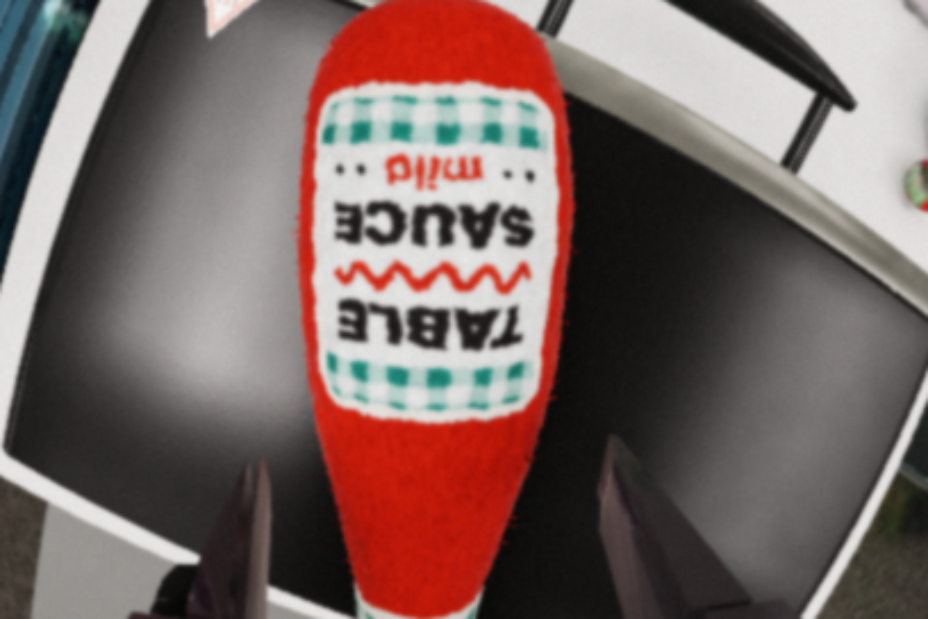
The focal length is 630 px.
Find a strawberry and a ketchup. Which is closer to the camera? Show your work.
Strawberry: at (924, 176), depth ≈ 36.0 cm
Ketchup: at (474, 212), depth ≈ 13.9 cm
Depths: 13.9 < 36.0
Closer: ketchup
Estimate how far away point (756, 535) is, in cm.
22.8
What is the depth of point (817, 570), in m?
0.232
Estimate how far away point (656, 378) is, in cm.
21.8
